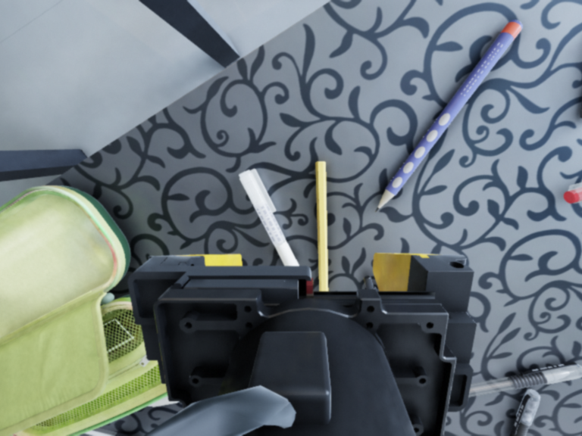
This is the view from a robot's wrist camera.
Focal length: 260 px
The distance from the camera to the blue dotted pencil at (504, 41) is 6.5 inches.
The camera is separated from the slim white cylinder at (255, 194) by 8.4 inches.
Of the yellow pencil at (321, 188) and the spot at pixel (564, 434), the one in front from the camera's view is the yellow pencil at (321, 188).
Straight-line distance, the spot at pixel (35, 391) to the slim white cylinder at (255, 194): 9.7 inches.
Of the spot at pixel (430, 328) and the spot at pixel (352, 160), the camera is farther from the spot at pixel (352, 160).
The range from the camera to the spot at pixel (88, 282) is 10.5 inches.
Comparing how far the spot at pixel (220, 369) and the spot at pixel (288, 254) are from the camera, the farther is the spot at pixel (288, 254).
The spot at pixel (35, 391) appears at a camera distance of 9.2 inches.
